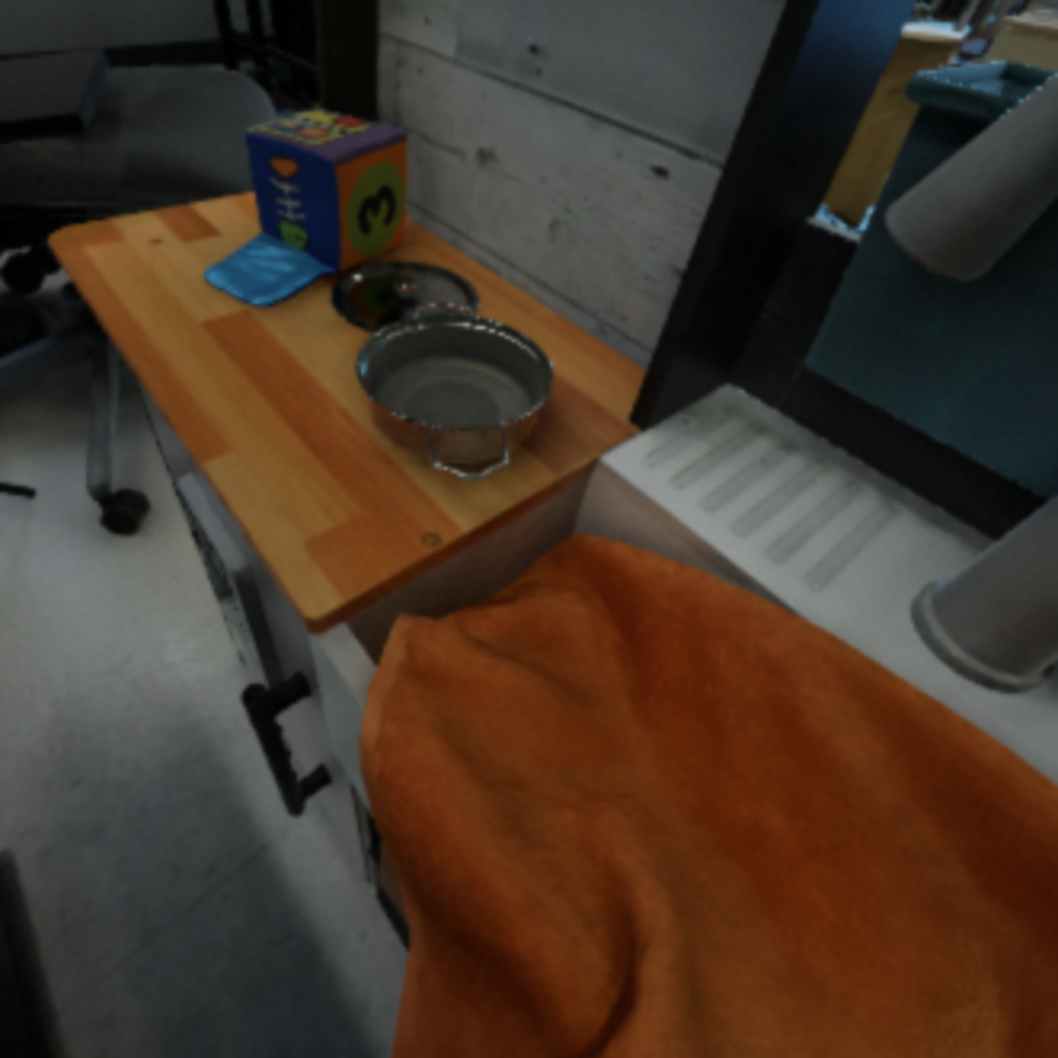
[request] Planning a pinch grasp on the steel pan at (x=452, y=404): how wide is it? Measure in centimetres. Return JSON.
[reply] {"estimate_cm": 9.9}
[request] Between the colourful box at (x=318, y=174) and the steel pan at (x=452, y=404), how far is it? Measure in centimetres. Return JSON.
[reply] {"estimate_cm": 17.8}
